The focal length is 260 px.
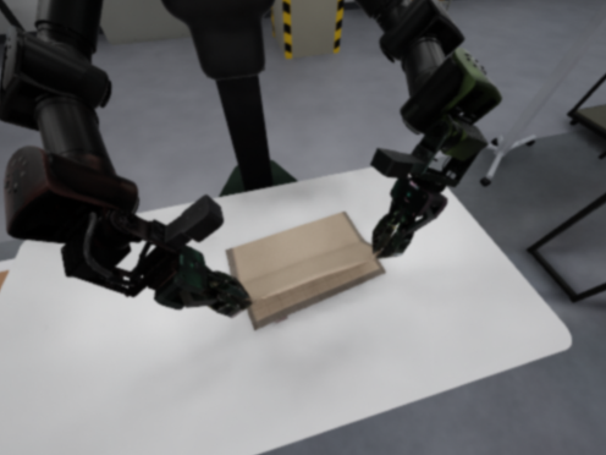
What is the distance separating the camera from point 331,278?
0.61m

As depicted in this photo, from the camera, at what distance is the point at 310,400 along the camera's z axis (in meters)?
0.47

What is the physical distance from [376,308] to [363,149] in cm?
177.7

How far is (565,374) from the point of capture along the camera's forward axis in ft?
3.94

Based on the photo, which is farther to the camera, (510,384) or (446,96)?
(510,384)

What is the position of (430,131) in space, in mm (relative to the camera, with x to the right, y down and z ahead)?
(199, -150, 403)

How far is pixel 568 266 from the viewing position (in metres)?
1.51

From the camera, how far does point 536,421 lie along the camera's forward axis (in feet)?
3.62

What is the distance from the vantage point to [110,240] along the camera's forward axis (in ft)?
0.97

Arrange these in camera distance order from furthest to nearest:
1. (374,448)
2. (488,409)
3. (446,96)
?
(488,409)
(374,448)
(446,96)

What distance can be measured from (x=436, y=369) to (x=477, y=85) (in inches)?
19.37

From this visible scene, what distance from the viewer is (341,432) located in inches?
42.31

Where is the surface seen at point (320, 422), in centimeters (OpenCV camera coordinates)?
(2.9, 33.8, 45.5)

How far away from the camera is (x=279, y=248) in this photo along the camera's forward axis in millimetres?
649

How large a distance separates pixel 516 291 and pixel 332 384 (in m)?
0.46

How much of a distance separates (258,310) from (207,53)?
647 millimetres

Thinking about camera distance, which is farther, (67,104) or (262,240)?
(262,240)
